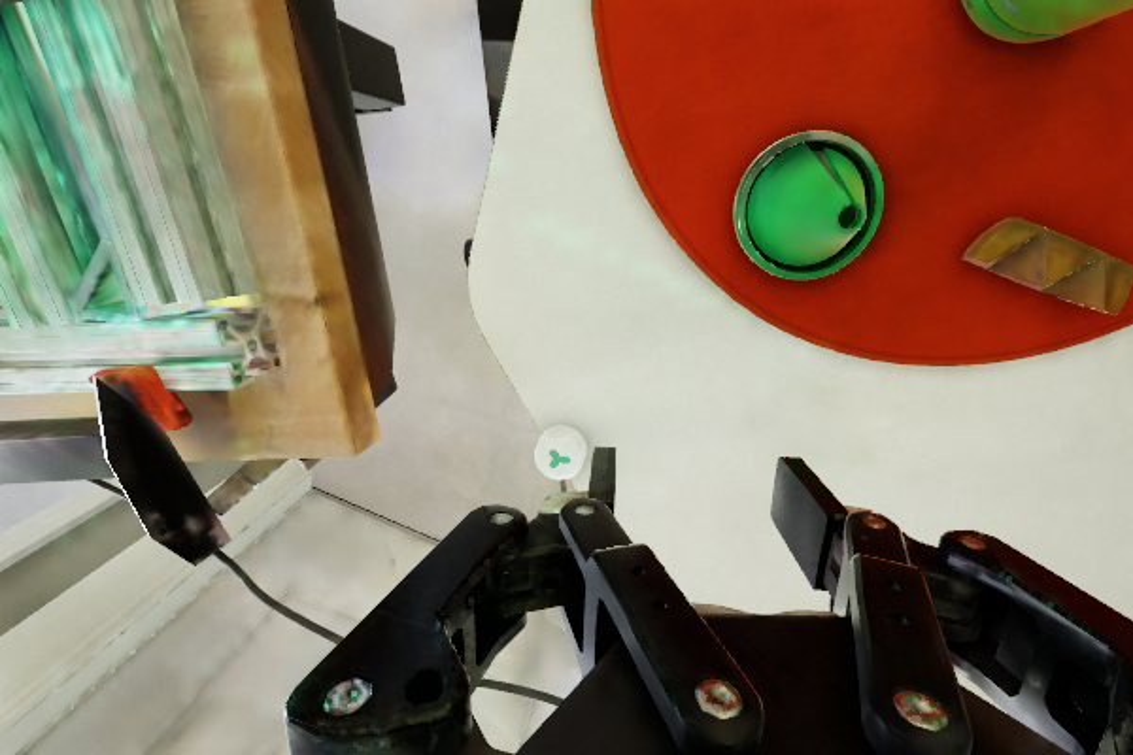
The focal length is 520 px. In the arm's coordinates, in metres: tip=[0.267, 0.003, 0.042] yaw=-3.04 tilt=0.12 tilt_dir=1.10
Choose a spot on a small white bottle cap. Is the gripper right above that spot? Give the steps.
Small white bottle cap: pixel (559, 461)
Going straight down, the gripper lands at: (678, 346)
Offset right in the image ≈ -0.066 m
Offset up in the image ≈ -0.073 m
Image right, in the arm's axes = (cos(yaw), sin(yaw)) = (cos(-3.04), sin(-3.04)) = (-0.995, -0.101)
Image up, in the arm's axes = (-sin(yaw), cos(yaw)) = (0.101, -0.995)
Move = offset right * image right + offset up * image up = -0.066 * (-0.995, -0.101) + (-0.073) * (0.101, -0.995) = (0.058, 0.079) m
Goal = tip + move = (0.267, 0.003) + (0.058, 0.079) = (0.325, 0.082) m
Length of the move = sqrt(0.058^2 + 0.079^2) = 0.098 m
Lined up (within 0.02 m)? 0.098 >= 0.02, so no
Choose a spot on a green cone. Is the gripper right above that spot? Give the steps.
Green cone: pixel (814, 197)
Going straight down, the gripper lands at: (678, 346)
Offset right in the image ≈ 0.046 m
Offset up in the image ≈ 0.086 m
Image right, in the arm's axes = (cos(yaw), sin(yaw)) = (cos(-3.04), sin(-3.04)) = (-0.995, -0.101)
Image up, in the arm's axes = (-sin(yaw), cos(yaw)) = (0.101, -0.995)
Move = offset right * image right + offset up * image up = 0.046 * (-0.995, -0.101) + 0.086 * (0.101, -0.995) = (-0.037, -0.090) m
Goal = tip + move = (0.267, 0.003) + (-0.037, -0.090) = (0.230, -0.087) m
Length of the move = sqrt((-0.037)^2 + (-0.090)^2) = 0.097 m
Lined up (within 0.02 m)? 0.097 >= 0.02, so no
